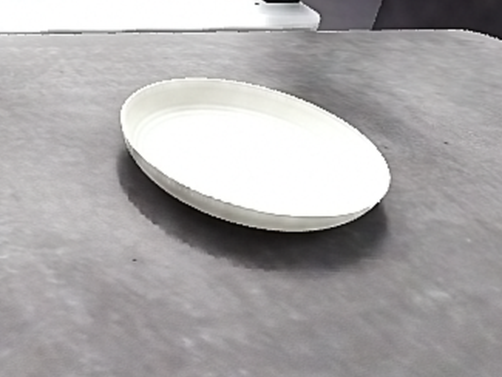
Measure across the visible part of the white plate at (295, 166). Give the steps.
Real span ~ 19.7 cm
Opposite edges: (120, 123), (387, 189)
Span in pixels = sqrt((387 - 120)**2 + (189 - 123)**2) = 275 px
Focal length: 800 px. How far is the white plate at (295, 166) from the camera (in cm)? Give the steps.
Depth = focal length * real span / span in pixels = 800 * 19.7 / 275 = 57.3 cm
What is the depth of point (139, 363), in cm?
40.3
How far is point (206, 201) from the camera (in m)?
0.50
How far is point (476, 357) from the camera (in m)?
0.46
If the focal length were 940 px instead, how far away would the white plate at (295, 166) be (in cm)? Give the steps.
Depth = focal length * real span / span in pixels = 940 * 19.7 / 275 = 67.3 cm
